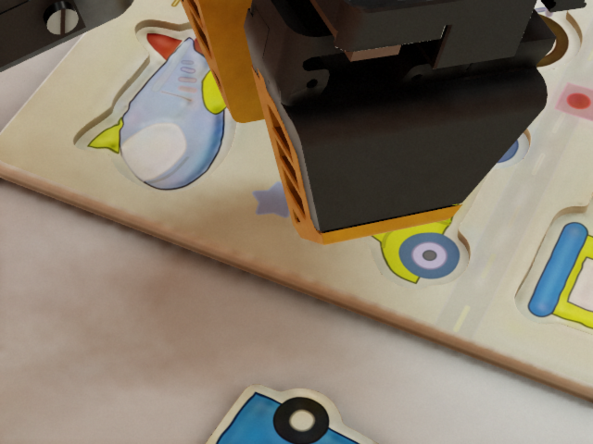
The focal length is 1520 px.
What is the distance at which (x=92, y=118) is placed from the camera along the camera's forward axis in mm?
444

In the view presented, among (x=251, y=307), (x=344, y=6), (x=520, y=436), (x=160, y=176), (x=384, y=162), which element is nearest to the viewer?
(x=344, y=6)

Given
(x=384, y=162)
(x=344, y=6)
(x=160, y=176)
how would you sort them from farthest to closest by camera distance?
1. (x=160, y=176)
2. (x=384, y=162)
3. (x=344, y=6)

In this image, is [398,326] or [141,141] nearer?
[398,326]

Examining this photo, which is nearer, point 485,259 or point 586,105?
point 485,259

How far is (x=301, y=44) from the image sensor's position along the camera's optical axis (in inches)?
11.32

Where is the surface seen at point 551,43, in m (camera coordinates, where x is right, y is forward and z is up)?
(0.053, 0.318, 0.038)

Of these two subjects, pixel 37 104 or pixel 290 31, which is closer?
pixel 290 31

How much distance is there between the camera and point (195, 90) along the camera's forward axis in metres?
0.457

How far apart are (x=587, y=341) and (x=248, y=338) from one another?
0.290 feet

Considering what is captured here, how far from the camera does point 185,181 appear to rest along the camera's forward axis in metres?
0.432

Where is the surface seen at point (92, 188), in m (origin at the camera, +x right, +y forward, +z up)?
(-0.057, 0.426, 0.009)

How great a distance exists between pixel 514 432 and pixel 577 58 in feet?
0.444

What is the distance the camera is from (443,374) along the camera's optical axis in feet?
1.293

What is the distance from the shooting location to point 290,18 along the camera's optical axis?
0.947 ft

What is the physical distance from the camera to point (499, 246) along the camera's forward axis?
1.360 ft

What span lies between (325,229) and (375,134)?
0.029 metres

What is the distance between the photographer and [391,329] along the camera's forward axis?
1.323ft

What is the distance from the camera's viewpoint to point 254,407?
0.382m

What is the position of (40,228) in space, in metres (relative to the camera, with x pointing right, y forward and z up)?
(-0.071, 0.424, -0.002)

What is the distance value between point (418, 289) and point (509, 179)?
47mm

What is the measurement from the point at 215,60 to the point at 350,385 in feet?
0.299
